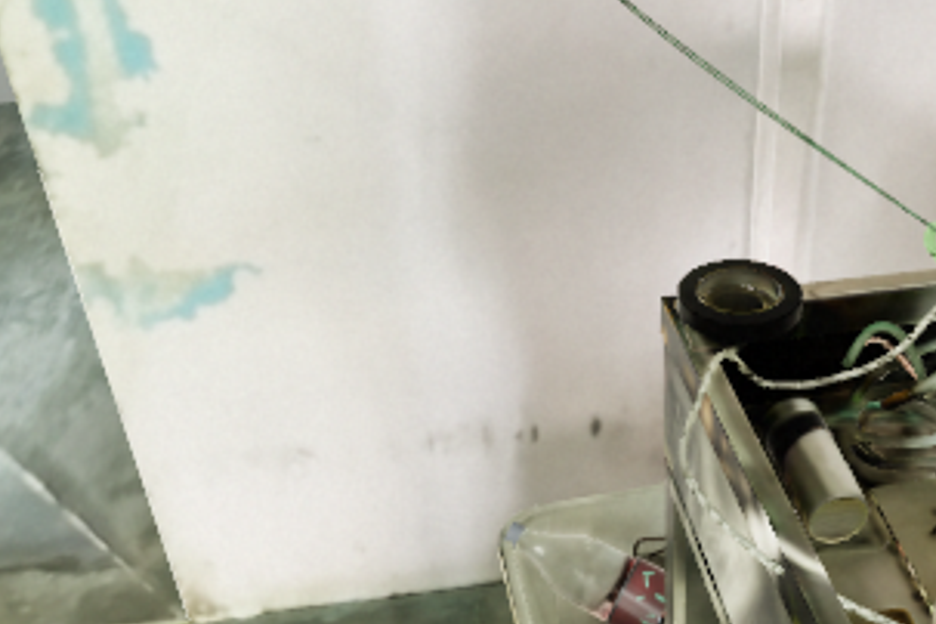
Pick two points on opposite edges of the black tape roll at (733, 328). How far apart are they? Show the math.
Real span: about 7.2 cm
Edge pixels: (677, 301), (802, 301)
Span in the image = 802 - 677 = 125 px
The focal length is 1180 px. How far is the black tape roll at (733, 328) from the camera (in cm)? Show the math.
Distance from the camera = focal length * real span / span in the image = 1180 * 7.2 / 125 = 68.0 cm
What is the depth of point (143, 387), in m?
1.553
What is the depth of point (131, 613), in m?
1.826
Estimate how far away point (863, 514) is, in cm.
65.6
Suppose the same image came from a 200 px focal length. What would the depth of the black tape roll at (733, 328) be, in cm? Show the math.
Distance from the camera = focal length * real span / span in the image = 200 * 7.2 / 125 = 11.5 cm
